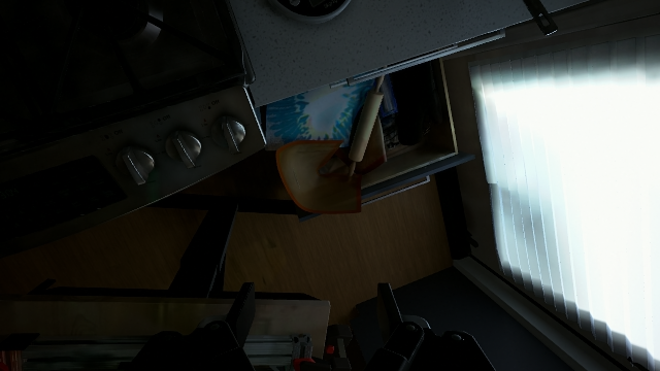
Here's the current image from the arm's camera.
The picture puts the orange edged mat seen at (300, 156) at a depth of 1162 millimeters.
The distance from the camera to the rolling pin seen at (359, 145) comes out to 1209 millimeters.
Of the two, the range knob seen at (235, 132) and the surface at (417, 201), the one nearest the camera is the range knob seen at (235, 132).
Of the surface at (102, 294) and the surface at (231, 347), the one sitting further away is the surface at (102, 294).
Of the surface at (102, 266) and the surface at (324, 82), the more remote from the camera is the surface at (102, 266).
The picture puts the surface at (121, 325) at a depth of 578 millimeters.
